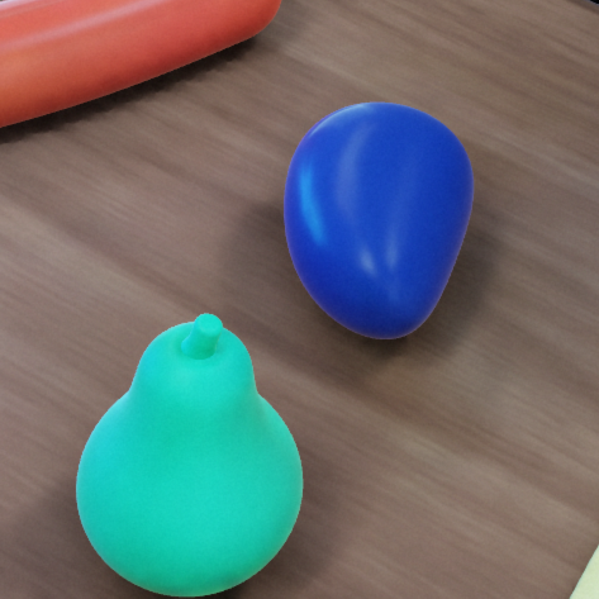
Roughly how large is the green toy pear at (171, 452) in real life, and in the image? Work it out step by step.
Physical span ~ 4.3 cm
Edge pixels: (133, 378), (240, 583)
Apparent span = sqrt((240 - 133)**2 + (583 - 378)**2) = 231 px
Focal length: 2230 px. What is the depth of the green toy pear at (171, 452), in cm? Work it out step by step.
Distance from the camera = focal length * physical span / apparent span = 2230 * 4.3 / 231 = 41.5 cm
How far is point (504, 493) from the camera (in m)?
0.443
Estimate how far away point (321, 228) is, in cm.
44.9
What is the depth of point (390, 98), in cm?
52.4
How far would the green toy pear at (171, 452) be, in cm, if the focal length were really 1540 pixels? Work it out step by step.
Distance from the camera = focal length * physical span / apparent span = 1540 * 4.3 / 231 = 28.7 cm
